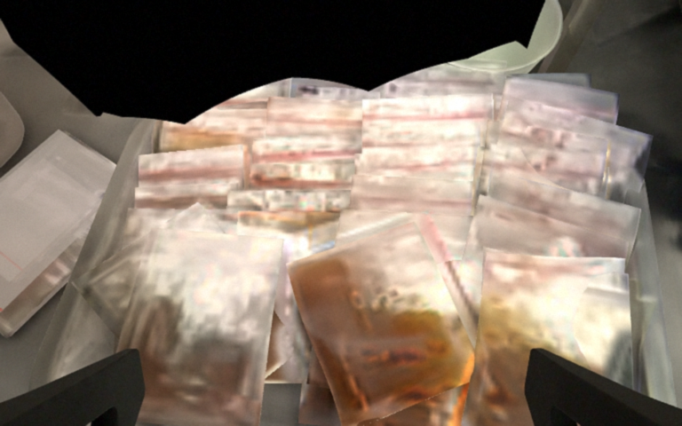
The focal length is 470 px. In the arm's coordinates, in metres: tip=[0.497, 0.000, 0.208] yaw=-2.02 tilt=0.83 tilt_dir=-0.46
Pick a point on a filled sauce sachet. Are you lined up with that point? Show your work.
Filled sauce sachet: at (384, 356)
Going straight down, the gripper lands at: (336, 415)
Offset right in the picture ≈ 0.024 m
Offset up in the picture ≈ 0.024 m
Picture right, in the arm's axes = (cos(yaw), sin(yaw)) = (cos(-2.02), sin(-2.02)) = (-0.434, -0.901)
Picture up, in the arm's axes = (-sin(yaw), cos(yaw)) = (0.901, -0.434)
Move = offset right × picture right + offset up × picture up = 0.024 × (-0.434, -0.901) + 0.024 × (0.901, -0.434) = (0.011, -0.032) m
Goal = tip + move = (0.497, 0.000) + (0.011, -0.032) = (0.508, -0.032) m
Length of the move = √(0.011² + (-0.032)²) = 0.034 m
Lined up (within 0.02 m)? 0.034 ≥ 0.02, so no
